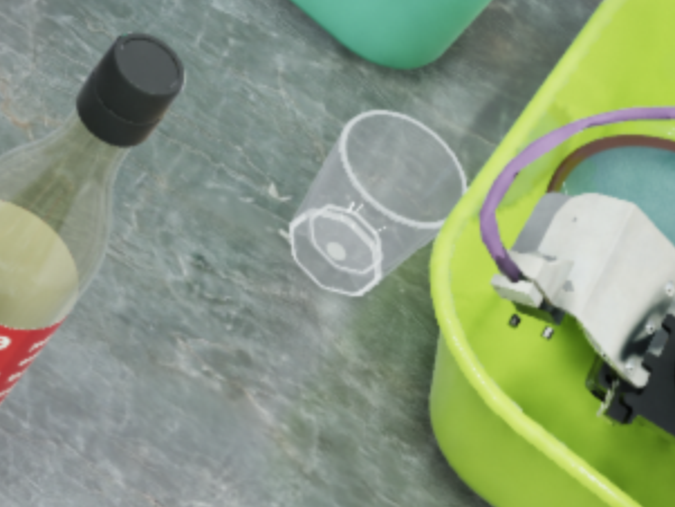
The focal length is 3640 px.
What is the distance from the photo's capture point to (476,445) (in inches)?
63.69

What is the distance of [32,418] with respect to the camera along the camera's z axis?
1.550m

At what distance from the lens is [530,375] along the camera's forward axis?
5.623 ft

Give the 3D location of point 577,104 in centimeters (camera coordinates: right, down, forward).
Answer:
(11.6, -7.2, 176.5)

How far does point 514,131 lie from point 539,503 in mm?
180

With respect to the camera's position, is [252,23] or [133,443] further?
[252,23]

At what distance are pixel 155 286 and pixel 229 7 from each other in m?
0.192

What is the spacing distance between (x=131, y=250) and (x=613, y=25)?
0.291 meters

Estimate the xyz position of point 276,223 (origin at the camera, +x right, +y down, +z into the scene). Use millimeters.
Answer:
(-28, -14, 1695)

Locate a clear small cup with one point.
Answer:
(368, 211)

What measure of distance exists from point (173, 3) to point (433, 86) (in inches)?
5.66

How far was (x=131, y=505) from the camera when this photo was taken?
1.549 meters

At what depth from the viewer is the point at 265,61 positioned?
175.7 cm

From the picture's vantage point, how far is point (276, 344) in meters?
1.648

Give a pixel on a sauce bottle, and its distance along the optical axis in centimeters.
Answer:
(16, 261), 138.6 centimeters

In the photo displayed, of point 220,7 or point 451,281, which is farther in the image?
point 220,7

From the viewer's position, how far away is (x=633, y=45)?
182.1 cm

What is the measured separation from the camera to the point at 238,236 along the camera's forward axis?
1677 millimetres
